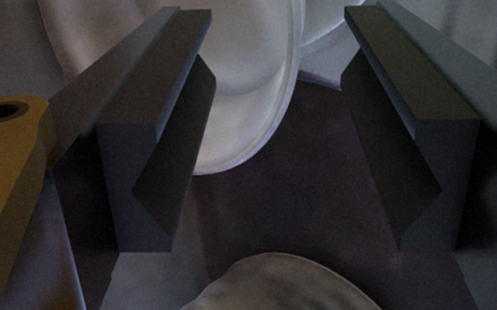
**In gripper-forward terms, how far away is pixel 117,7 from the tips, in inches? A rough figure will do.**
Pixel 117,7 is 4 in ahead.

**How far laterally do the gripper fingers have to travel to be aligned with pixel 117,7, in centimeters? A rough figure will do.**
Just about 7 cm to the left.

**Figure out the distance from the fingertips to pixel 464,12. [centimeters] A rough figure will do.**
Around 7 cm to pixel 464,12.

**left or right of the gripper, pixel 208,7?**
Left.

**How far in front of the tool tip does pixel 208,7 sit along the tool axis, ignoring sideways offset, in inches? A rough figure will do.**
Pixel 208,7: 3 in.

